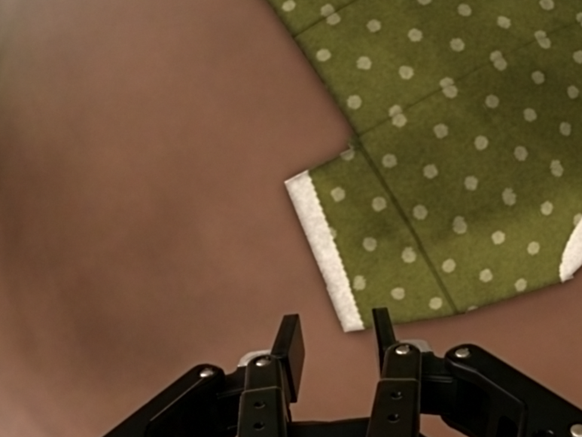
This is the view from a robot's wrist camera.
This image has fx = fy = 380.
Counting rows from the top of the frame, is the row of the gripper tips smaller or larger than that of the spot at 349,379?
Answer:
smaller
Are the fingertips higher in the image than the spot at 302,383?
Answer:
yes
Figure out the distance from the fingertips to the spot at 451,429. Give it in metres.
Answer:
0.163 metres
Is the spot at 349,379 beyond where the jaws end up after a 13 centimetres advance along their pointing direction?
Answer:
no
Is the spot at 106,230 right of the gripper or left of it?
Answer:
left
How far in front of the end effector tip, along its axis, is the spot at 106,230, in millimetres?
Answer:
104 millimetres
